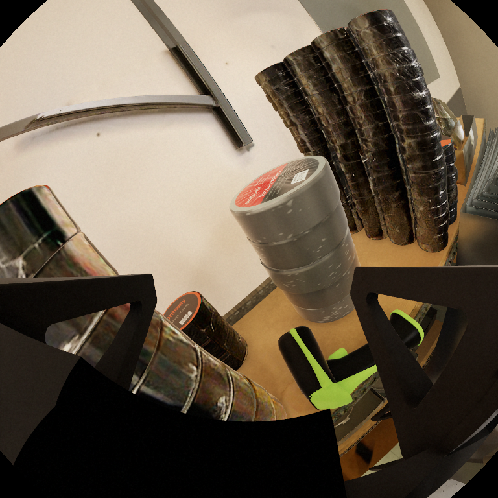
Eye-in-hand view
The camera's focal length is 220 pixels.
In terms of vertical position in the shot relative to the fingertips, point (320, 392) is further down.
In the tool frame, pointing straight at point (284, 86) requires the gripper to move up.
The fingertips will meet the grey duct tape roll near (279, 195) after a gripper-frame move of 31 mm right, 27 mm up and 161 mm forward.
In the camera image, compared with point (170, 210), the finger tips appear lower.
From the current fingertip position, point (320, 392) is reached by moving 80 mm right, 179 mm down and 65 mm forward.
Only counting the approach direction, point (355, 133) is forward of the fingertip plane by 267 mm.
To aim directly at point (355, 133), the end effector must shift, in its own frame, up.
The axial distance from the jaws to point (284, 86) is 285 mm.
